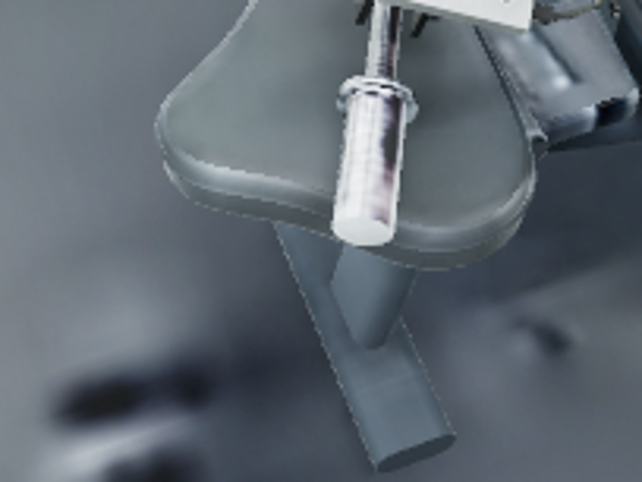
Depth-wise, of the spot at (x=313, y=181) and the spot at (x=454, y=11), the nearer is the spot at (x=454, y=11).
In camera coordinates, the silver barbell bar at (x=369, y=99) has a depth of 1.17 metres.
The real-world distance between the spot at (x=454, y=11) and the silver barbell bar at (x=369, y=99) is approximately 0.16 metres.
